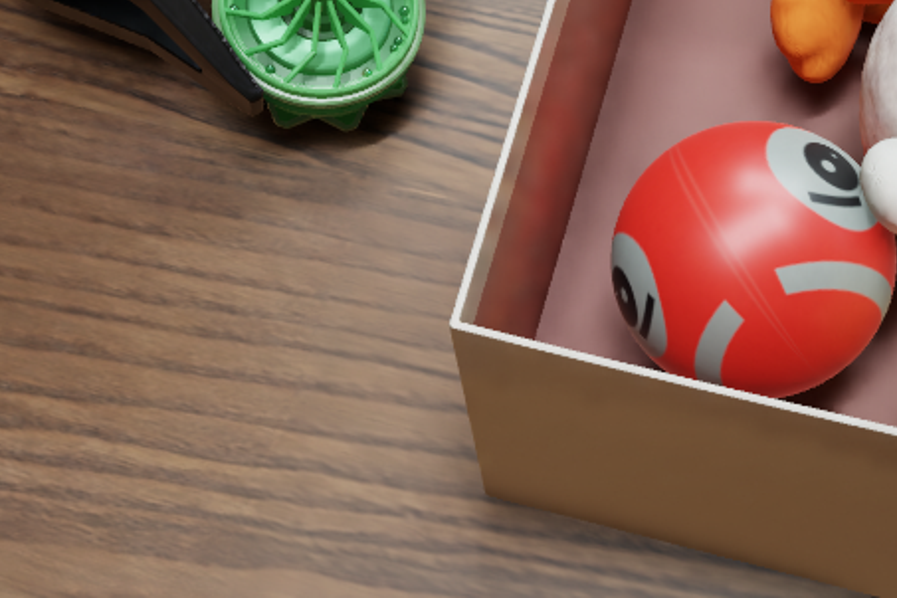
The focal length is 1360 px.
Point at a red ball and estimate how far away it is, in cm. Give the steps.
Pixel: (707, 230)
Endpoints: (618, 221), (892, 290)
Size in the image = √((892 - 618)² + (290 - 221)²) = 283 px
Real size ≈ 5.6 cm
Distance = focal length · real size / size in the image = 1360 · 5.6 / 283 = 26.9 cm
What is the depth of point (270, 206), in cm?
33.6
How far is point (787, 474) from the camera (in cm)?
23.2
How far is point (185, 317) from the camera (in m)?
0.324
